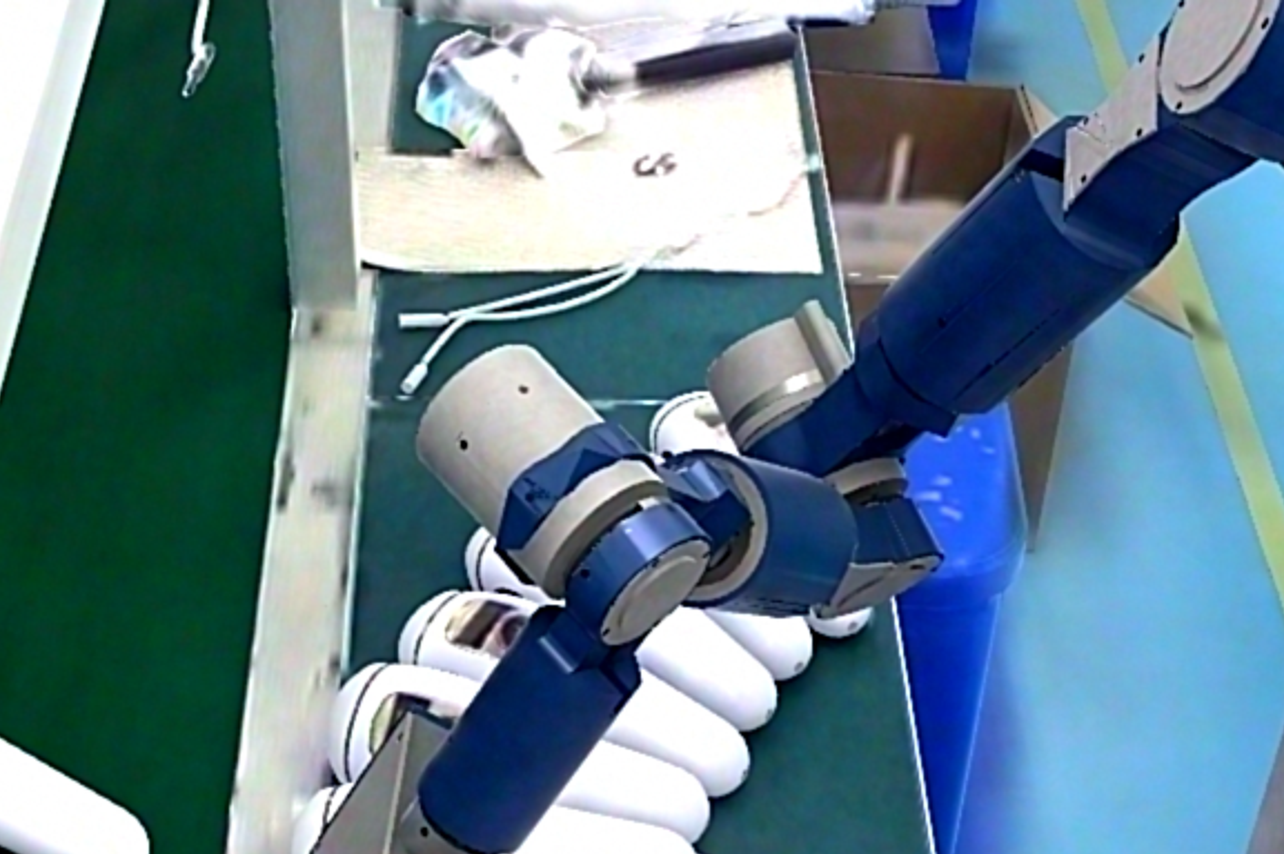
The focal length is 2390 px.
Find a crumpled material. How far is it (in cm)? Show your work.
Pixel: (477, 85)
Edge pixels: (418, 96), (587, 90)
Apparent size = √((587 − 418)² + (96 − 90)²) = 169 px
True size ≈ 11.7 cm
Distance from the camera = focal length × true size / apparent size = 2390 × 11.7 / 169 = 165.5 cm
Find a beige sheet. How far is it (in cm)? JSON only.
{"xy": [428, 216], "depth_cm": 156.1}
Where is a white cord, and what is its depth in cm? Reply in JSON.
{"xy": [475, 314], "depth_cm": 148.0}
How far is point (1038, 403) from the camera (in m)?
2.394
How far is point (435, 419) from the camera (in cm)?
78.7
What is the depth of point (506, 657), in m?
0.800
